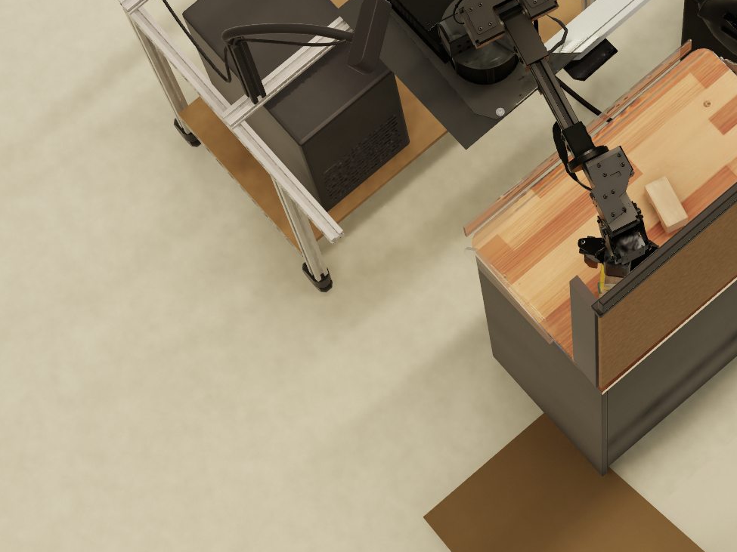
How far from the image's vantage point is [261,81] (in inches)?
126.57

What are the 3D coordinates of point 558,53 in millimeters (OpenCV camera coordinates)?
(238, -277, 3179)

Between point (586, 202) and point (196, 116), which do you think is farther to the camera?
point (196, 116)

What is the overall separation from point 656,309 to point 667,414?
65.2cm

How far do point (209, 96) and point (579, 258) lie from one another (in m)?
0.517

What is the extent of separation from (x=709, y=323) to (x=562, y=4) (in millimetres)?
608

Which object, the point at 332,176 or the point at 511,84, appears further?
the point at 332,176

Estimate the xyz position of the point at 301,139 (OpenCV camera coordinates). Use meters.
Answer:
(-0.086, -0.177, 3.286)

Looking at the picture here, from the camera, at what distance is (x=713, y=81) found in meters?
3.188

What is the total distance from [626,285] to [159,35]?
0.842 m

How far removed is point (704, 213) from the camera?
2.729m

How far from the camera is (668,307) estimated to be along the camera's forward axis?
117.55 inches

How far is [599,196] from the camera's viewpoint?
2778 millimetres

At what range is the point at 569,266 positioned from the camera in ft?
10.299

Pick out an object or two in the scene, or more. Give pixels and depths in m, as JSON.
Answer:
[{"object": "long plain wooden block", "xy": [661, 196], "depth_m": 3.123}]

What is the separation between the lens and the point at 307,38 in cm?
332.4

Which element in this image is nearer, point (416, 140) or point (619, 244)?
point (619, 244)

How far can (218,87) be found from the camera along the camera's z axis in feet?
11.697
